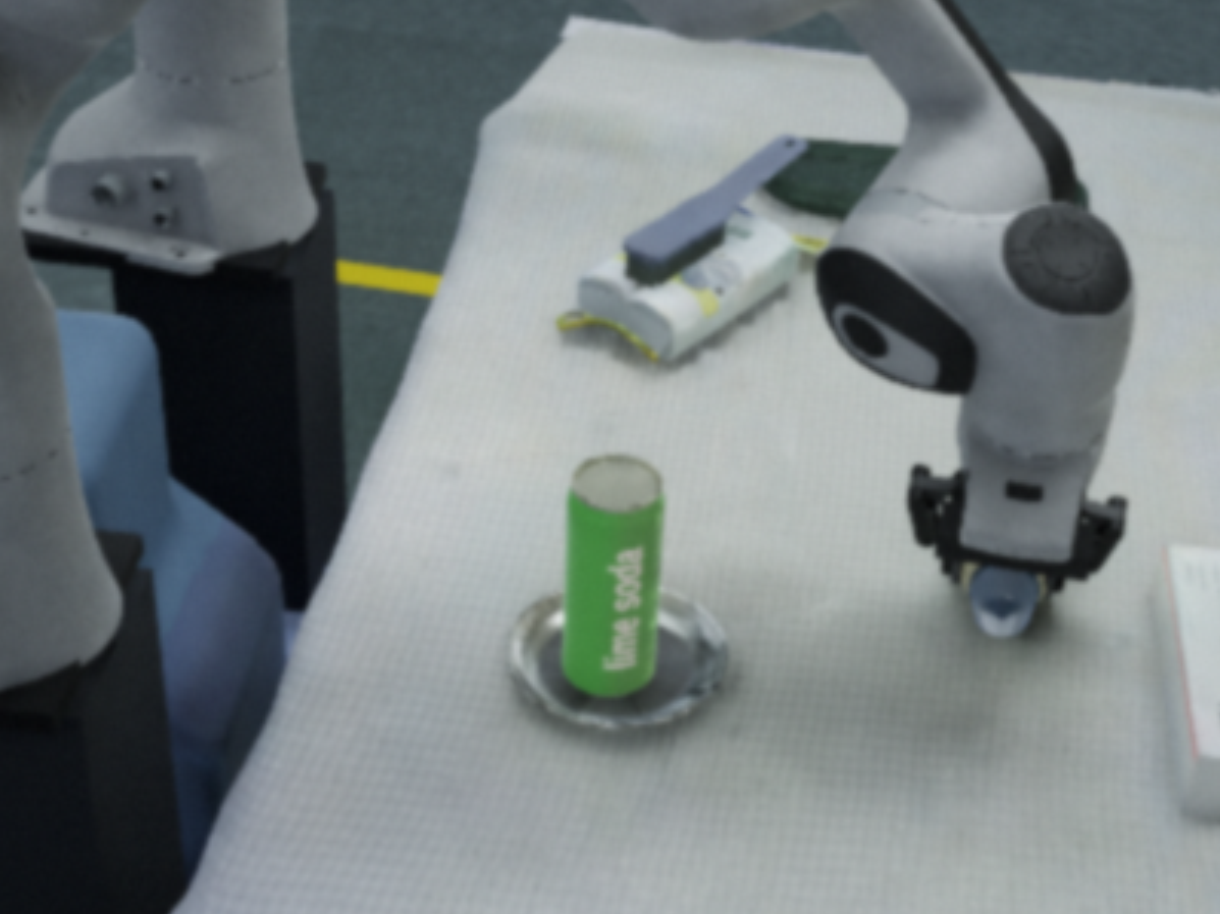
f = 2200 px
How much is the width of the green drink can, in m? Tell me briefly.
Answer:
Close to 0.05 m.
How much is the distance from the green drink can at (616, 600) to the silver metal plate at (698, 670), in m? Tell me briefly.
Answer:
About 0.10 m apart.
Next: overall length of the green drink can. In m, please. Answer in a sentence.
Answer:
That's around 0.15 m.
